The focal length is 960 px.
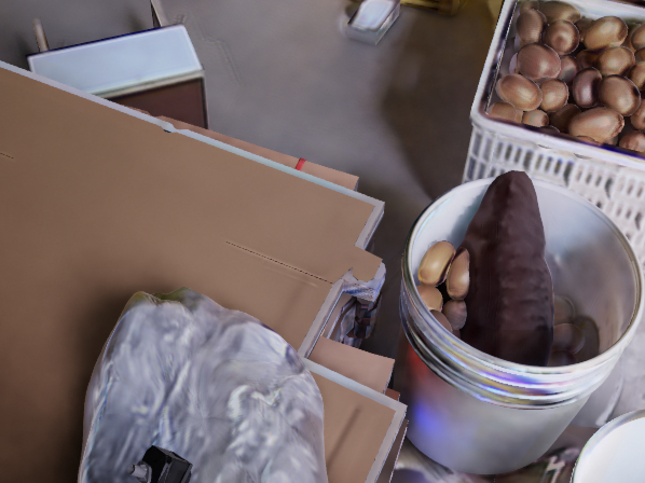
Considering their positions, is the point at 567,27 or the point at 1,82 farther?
the point at 567,27

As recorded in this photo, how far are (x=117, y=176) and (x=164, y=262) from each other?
0.158 m

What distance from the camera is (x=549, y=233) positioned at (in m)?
1.345

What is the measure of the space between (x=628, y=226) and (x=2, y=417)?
39.10 inches

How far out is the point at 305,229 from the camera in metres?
1.245

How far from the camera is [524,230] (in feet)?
4.118

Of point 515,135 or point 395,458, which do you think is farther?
point 515,135

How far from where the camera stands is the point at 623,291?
1246 millimetres

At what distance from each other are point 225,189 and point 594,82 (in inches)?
24.67

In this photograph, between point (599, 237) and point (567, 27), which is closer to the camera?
point (599, 237)

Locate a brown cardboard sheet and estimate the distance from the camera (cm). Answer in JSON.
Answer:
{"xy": [285, 168], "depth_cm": 130.8}

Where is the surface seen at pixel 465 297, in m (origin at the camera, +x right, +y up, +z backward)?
(0.191, -0.074, -1.286)

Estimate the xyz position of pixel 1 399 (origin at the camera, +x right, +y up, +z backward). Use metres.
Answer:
(-0.361, -0.178, -1.085)

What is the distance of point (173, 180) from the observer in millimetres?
1284

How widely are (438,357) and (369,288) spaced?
121 millimetres

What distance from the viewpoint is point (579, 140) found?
1.426 metres

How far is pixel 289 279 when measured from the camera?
1197mm

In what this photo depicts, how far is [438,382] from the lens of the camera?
4.058 feet
